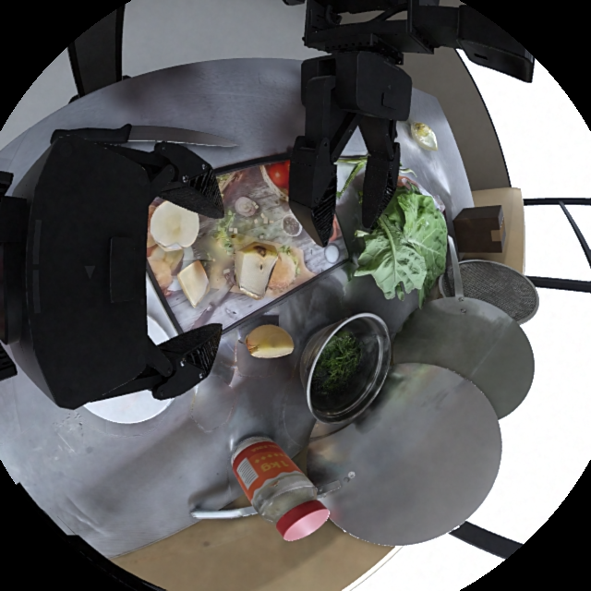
Can you tell how far the round grey metal pan @ x=502, y=355 is from the camera (centimetres)? Just the number.
36.2
Would you say the clear container @ x=263, y=485 or the surface at x=426, y=243 is farther from the camera?
surface at x=426, y=243
Depth estimate for the green leaf @ x=392, y=268, please. I need it in centimetres. Just the number.
34.7
How big is the depth gap between the surface at x=222, y=308 and the surface at x=153, y=344 (centimetres)? Just the number.
20.1
What's the camera's distance to the surface at x=287, y=283 (centimetres)? Just the number.
34.6
Camera distance of the surface at x=220, y=359 (centimetres)? Just the number.
30.8
